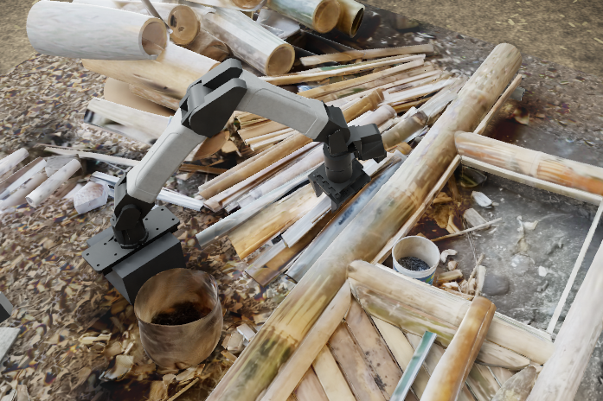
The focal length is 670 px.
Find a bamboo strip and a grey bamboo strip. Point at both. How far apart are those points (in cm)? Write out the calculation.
Bamboo strip: at (214, 204), depth ~ 152.6 cm
Grey bamboo strip: at (291, 239), depth ~ 146.4 cm
Difference in the image plane ~ 19.6 cm
Depth difference = 152.6 - 146.4 = 6.2 cm
Straight-line distance = sqrt(difference in the image plane**2 + depth difference**2) = sqrt(19.6**2 + 6.2**2) = 20.6 cm
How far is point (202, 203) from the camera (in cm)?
156.1
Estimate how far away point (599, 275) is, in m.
1.28
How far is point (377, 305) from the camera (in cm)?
127.3
